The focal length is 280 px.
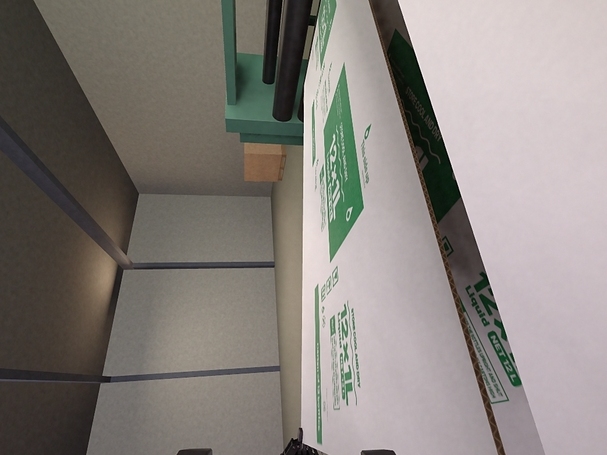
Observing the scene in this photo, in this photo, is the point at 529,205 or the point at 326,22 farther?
the point at 326,22

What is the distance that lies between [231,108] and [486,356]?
1.680 m

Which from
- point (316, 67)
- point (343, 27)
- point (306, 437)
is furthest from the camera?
point (316, 67)

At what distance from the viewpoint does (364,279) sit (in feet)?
1.192

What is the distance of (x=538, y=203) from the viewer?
12.1 centimetres

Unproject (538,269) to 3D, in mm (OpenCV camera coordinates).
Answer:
(95, 17, 119)

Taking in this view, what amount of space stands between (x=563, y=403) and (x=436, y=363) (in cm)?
10.9

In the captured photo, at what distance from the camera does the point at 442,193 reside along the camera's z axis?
0.445 metres

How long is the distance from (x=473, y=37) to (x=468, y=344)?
178 mm

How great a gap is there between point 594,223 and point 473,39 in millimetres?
112

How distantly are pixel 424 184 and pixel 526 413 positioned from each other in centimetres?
27.2

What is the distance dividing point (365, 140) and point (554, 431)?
14.92 inches

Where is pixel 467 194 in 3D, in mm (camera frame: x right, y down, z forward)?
(87, -17, 157)

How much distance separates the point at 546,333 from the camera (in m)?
0.114

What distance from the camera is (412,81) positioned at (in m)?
0.533

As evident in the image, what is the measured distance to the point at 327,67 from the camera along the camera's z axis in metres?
0.811

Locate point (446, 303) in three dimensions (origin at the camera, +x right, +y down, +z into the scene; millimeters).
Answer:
(104, 56, 210)

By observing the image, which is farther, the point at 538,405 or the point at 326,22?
the point at 326,22

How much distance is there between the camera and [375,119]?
40.2 centimetres

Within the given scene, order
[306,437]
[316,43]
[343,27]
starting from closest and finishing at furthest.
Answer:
1. [306,437]
2. [343,27]
3. [316,43]

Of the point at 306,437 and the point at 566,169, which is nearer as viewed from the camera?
the point at 566,169

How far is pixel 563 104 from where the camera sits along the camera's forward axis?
0.115 meters

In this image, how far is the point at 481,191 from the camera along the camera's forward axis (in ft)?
0.485
